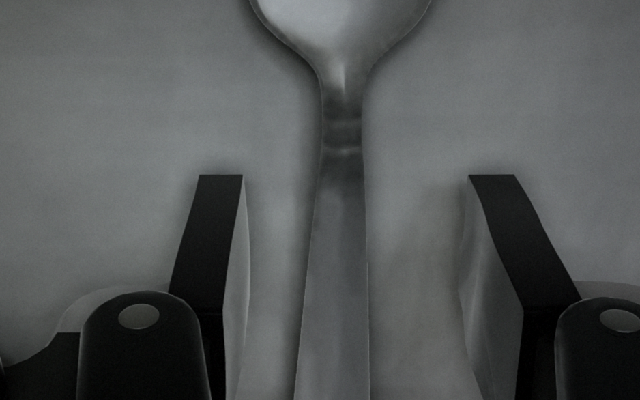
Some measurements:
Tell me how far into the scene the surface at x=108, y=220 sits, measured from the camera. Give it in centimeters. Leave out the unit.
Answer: 13.9
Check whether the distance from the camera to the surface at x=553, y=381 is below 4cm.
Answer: No.
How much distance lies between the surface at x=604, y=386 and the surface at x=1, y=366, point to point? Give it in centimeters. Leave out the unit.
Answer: 5.6
